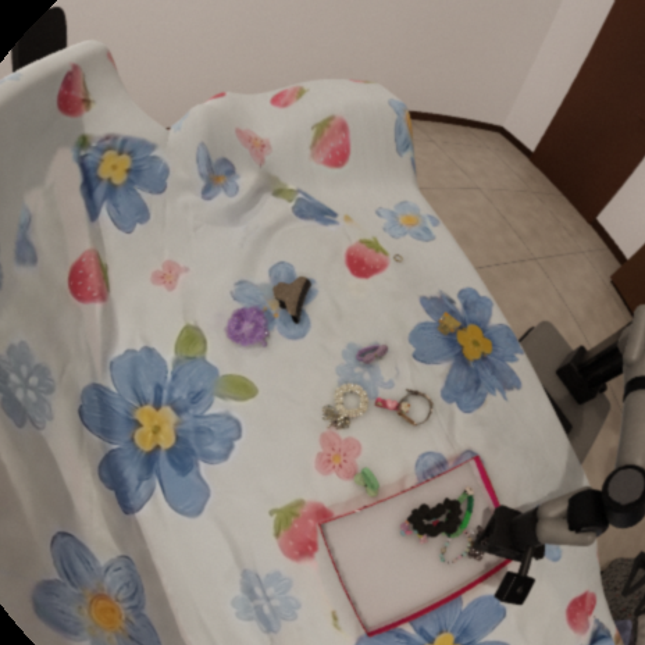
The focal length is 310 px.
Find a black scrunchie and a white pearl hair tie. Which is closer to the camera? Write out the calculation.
Black scrunchie: at (421, 515), depth ≈ 41.3 cm
White pearl hair tie: at (356, 412), depth ≈ 50.3 cm
Compare the depths: 41.3 < 50.3
Closer: black scrunchie
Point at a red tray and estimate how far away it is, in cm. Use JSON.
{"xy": [399, 588], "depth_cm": 37.6}
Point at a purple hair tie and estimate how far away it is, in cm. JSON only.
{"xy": [243, 330], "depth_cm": 52.6}
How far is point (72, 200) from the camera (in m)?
0.36
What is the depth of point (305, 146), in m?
0.72
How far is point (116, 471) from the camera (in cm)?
31.7
